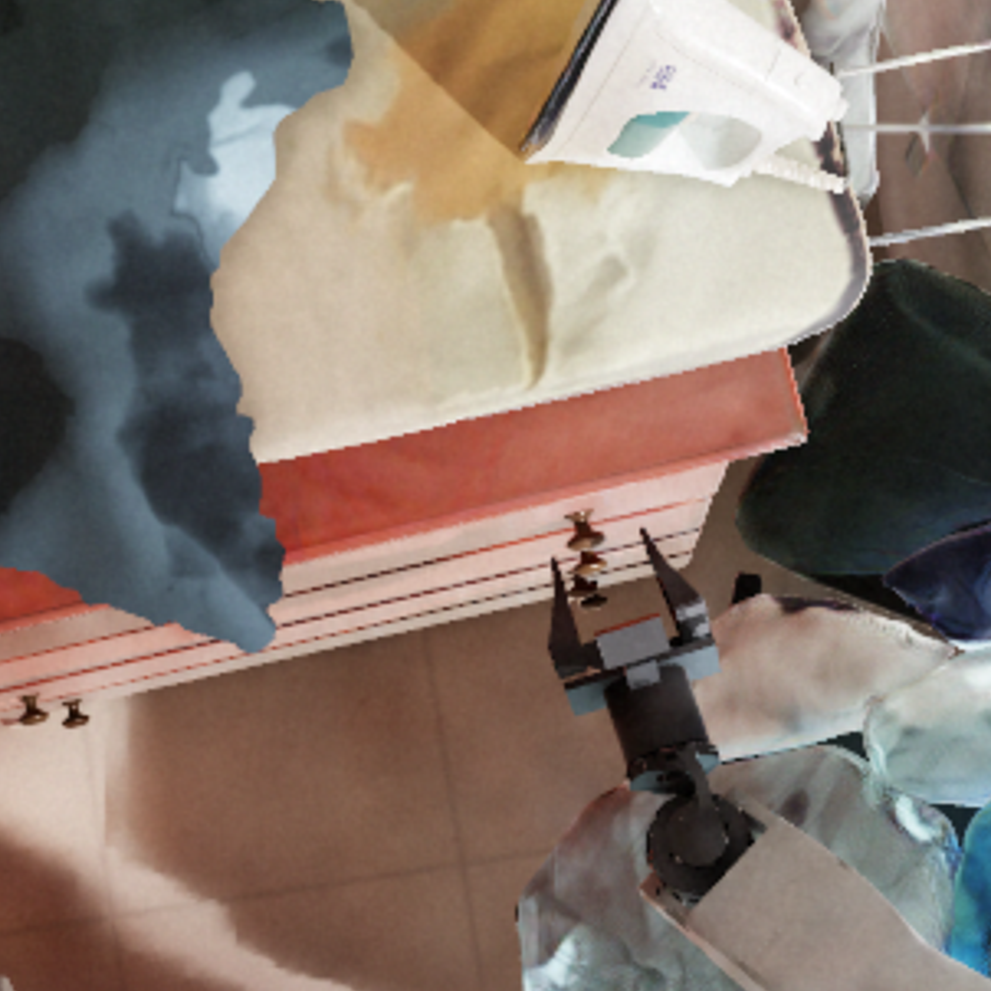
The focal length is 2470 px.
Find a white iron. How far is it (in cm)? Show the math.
Pixel: (641, 31)
Opposite edges: (565, 42), (822, 69)
Apparent span = √((822 − 565)² + (69 − 42)²) = 258 px
Physical span ≈ 13.0 cm
Distance = focal length × physical span ÷ apparent span = 2470 × 13.0 ÷ 258 = 124.5 cm
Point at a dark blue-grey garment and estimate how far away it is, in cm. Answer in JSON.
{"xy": [73, 375], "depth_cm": 133.0}
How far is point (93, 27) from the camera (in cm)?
137.4
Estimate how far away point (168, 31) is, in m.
1.373
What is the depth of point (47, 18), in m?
1.390
